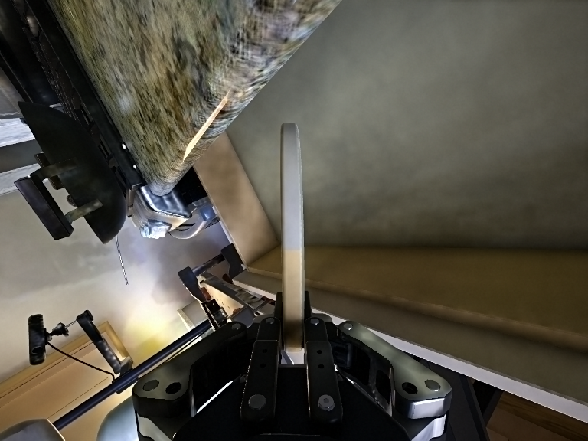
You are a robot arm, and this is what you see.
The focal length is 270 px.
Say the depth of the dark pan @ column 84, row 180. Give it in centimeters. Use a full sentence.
The distance from the camera to the dark pan @ column 84, row 180 comes out to 40.6 centimetres.
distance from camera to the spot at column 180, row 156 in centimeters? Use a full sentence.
The range from the camera to the spot at column 180, row 156 is 26.1 centimetres.
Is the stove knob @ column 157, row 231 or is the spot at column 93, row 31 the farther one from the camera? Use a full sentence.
Between the stove knob @ column 157, row 231 and the spot at column 93, row 31, the object deeper in the scene is the stove knob @ column 157, row 231.
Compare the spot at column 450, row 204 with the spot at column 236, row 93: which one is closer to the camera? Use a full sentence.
From the camera's viewpoint, the closer of the spot at column 450, row 204 and the spot at column 236, row 93 is the spot at column 236, row 93.
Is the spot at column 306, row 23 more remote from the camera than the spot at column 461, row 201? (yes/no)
No
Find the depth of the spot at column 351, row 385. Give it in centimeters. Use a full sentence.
Relative to the camera, the spot at column 351, row 385 sits at a depth of 11.1 centimetres.
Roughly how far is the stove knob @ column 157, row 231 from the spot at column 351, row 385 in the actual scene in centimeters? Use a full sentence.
The stove knob @ column 157, row 231 and the spot at column 351, row 385 sit about 57.0 centimetres from each other.
